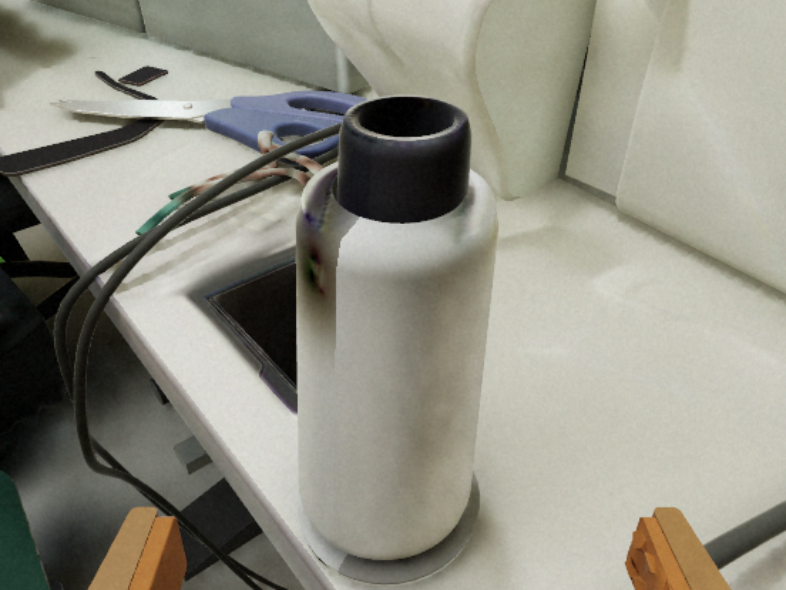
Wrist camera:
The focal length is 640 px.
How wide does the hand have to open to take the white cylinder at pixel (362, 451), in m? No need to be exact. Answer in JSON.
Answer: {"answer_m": 0.04}
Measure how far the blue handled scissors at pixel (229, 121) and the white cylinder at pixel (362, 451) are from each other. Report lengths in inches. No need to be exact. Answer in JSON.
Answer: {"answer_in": 12}
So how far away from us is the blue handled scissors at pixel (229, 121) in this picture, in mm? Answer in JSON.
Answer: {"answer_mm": 385}
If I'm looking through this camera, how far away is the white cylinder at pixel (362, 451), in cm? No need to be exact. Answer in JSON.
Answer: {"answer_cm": 15}
